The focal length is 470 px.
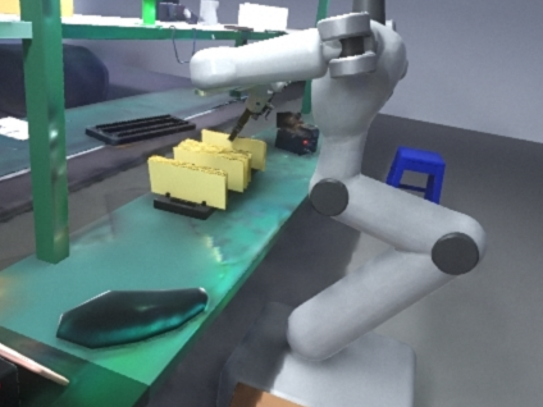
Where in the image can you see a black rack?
[105,131]

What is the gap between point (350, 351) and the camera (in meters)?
1.545

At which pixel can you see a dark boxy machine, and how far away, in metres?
(296, 136), 1.898 metres

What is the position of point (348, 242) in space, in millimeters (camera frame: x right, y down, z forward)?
(488, 247, 2960)

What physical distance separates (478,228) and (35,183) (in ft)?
3.393

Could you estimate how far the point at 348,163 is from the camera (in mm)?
1226

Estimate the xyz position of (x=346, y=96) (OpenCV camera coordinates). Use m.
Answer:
(0.174, -0.249, 1.096)

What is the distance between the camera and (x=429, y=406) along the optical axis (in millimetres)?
1741

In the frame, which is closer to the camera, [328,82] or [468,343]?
[328,82]

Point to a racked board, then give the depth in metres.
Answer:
(201, 184), 1.215 metres

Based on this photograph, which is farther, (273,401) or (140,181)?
(140,181)

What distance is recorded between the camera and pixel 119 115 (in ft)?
6.794

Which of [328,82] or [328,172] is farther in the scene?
[328,172]

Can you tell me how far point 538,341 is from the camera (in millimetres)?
2245

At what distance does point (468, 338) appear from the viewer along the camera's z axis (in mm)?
2180

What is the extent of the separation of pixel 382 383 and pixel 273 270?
1.137 metres

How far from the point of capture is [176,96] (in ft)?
8.636

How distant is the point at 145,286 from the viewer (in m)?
0.901

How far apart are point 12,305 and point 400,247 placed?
91.6 centimetres

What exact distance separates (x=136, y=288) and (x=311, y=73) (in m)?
0.560
